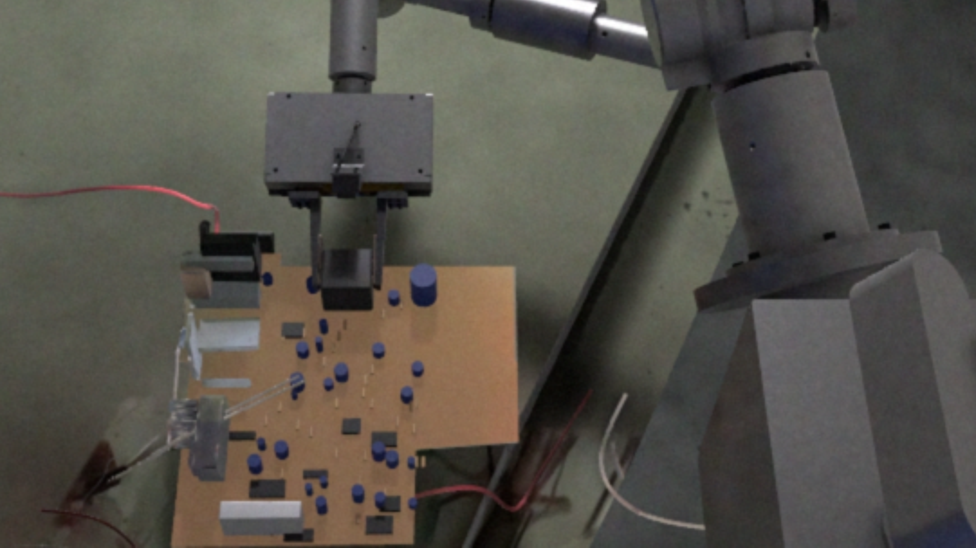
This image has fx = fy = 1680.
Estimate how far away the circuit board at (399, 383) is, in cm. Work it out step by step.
Real size ≈ 28.4 cm
Edge pixels: (189, 383), (517, 383)
Size in the image = 517 - 189 = 328 px
Depth = focal length × real size / size in the image = 1680 × 28.4 / 328 = 145.5 cm
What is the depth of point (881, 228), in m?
1.101
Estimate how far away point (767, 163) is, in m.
1.097
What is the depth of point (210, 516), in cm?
138.7
